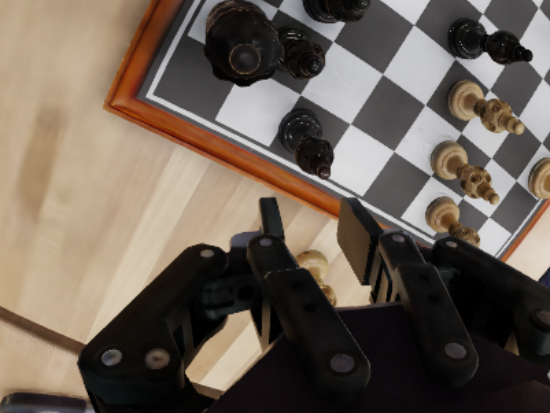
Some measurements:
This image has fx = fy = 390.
**Question:** Give the along-axis distance from the fingertip plane to the dark utility knife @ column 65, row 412.
a: 11.9 cm b: 8.3 cm
**Answer:** a

**Question:** Is 40 cm more than the distance from the fingertips to point column 132, row 247?
a: Yes b: No
**Answer:** a

**Question:** How far forward of the tool tip is point column 336, row 154, along the tool axis?
a: 14.9 cm b: 9.6 cm
**Answer:** b

**Question:** Which side of the fingers is the dark utility knife on, and how far over?
a: 24.0 cm to the right b: 24.0 cm to the left
**Answer:** b

**Question:** How big a vertical shift, in the tool frame, aims the gripper at the dark utility knife?
a: 31.4 cm down b: 31.4 cm up
**Answer:** a

**Question:** If you want to line up with point column 336, row 154, is it a left or a right move?
a: right b: left
**Answer:** a

